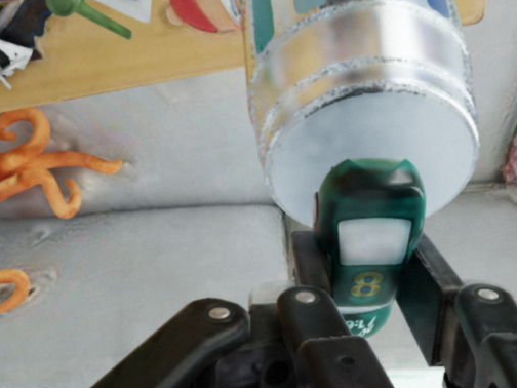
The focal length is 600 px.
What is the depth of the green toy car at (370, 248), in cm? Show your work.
Real span ~ 2.5 cm
Opposite edges: (316, 248), (415, 248)
Apparent span = 415 - 316 = 99 px
Distance from the camera = focal length * real span / apparent span = 600 * 2.5 / 99 = 15.2 cm
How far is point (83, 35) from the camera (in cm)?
41.6
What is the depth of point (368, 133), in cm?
17.2
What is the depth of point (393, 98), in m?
0.16
